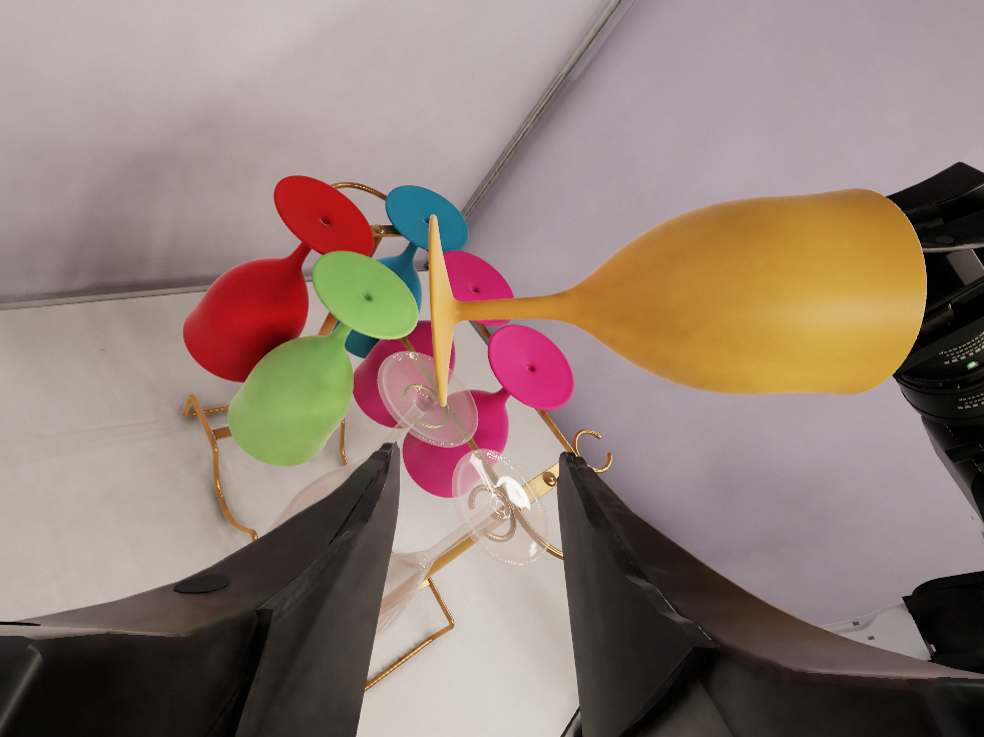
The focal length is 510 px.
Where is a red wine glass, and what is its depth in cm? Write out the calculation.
Pixel: (235, 334)
Edges: (217, 376), (341, 192)
Apparent span = √((341 − 217)² + (376 − 192)²) = 222 px
Physical span ≈ 18.2 cm
Distance = focal length × physical span ÷ apparent span = 510 × 18.2 ÷ 222 = 41.8 cm
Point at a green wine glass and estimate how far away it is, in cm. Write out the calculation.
Pixel: (311, 380)
Edges: (256, 458), (384, 265)
Apparent span = √((384 − 256)² + (458 − 265)²) = 232 px
Physical span ≈ 18.1 cm
Distance = focal length × physical span ÷ apparent span = 510 × 18.1 ÷ 232 = 39.8 cm
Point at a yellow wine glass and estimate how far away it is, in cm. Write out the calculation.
Pixel: (845, 276)
Edges: (430, 316), (926, 287)
Apparent span = √((926 − 430)² + (316 − 287)²) = 497 px
Physical span ≈ 16.8 cm
Distance = focal length × physical span ÷ apparent span = 510 × 16.8 ÷ 497 = 17.2 cm
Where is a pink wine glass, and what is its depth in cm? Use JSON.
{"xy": [521, 346], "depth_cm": 39.6}
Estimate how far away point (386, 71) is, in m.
0.638
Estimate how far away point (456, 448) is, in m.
0.430
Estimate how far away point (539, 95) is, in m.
0.862
